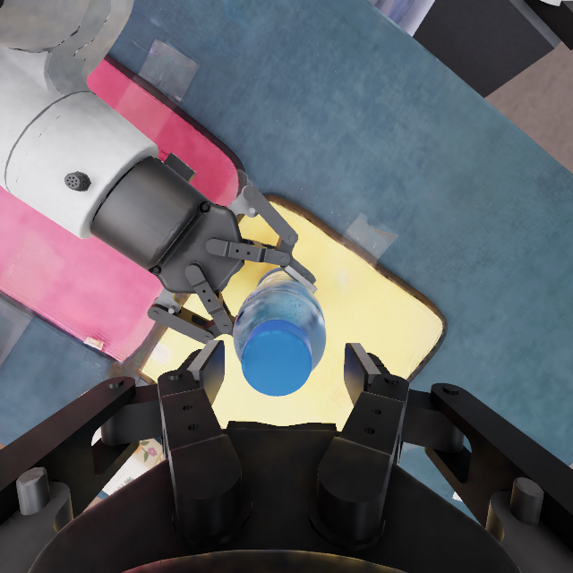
Estimate the depth separation of the point at (441, 318) relative to the point at (55, 522). I need it in mm. Number only. 304
Estimate the depth separation of the point at (293, 396) relative to the point at (217, 352). I need it in mm. Number only. 248
Estimate the depth separation of the point at (152, 61) relative to the point at (64, 506). I need it in mm. Number only. 258
What's the camera depth reading for the point at (162, 492)? I need it in mm. Number only. 60
Between the point at (293, 396) and the point at (55, 522), what's the distance? I need it in mm. Number only. 340
